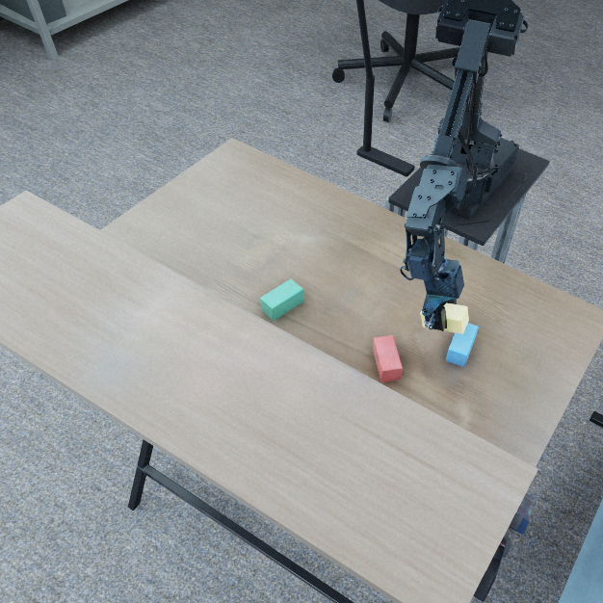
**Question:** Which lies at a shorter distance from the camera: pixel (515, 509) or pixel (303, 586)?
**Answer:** pixel (515, 509)

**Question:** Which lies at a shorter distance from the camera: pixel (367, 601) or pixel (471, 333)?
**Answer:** pixel (471, 333)

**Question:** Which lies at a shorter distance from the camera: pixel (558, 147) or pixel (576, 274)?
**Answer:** pixel (576, 274)

